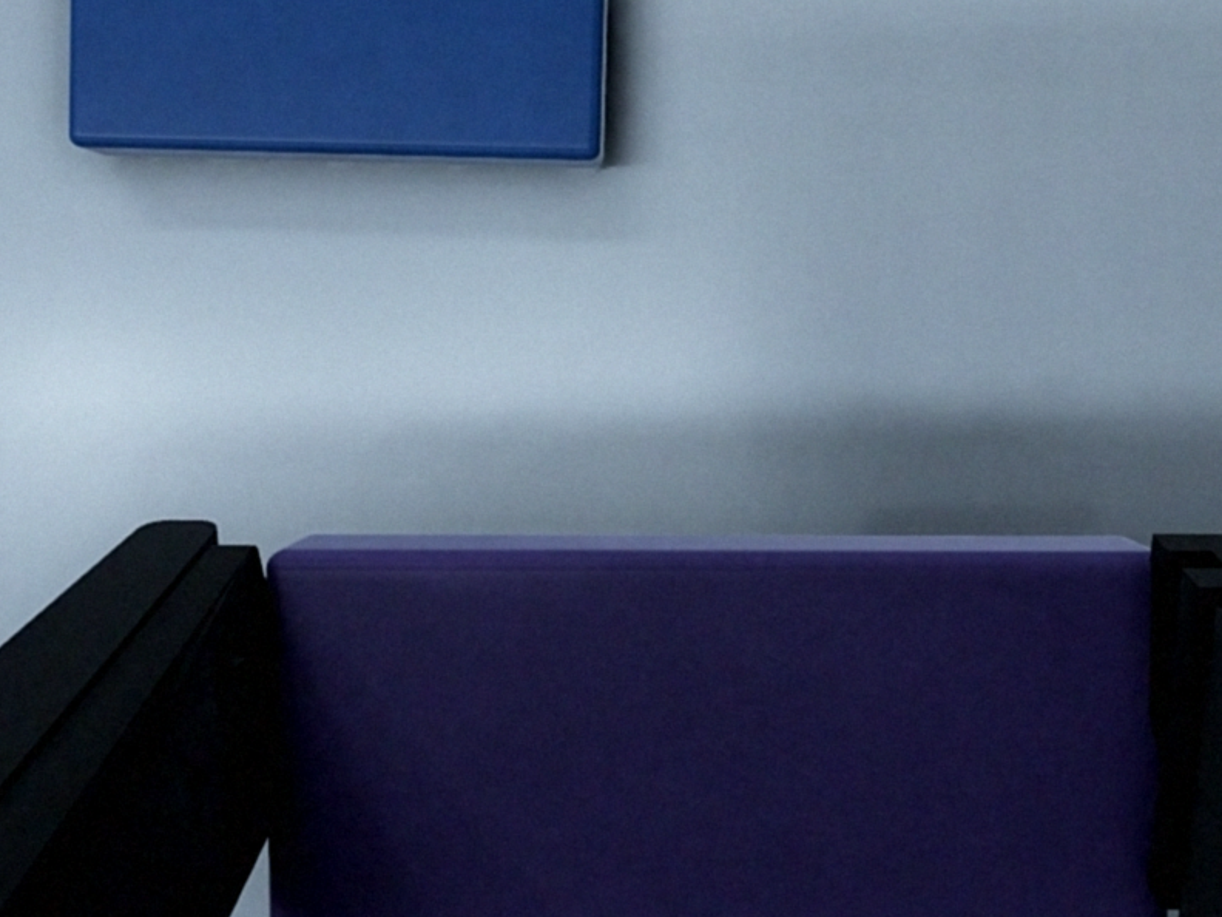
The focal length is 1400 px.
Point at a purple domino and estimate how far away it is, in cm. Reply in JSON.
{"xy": [472, 794], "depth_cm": 6.6}
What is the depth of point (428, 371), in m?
0.12
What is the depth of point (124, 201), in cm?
12.0
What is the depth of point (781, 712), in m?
0.07
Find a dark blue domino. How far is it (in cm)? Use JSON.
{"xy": [243, 34], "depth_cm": 11.2}
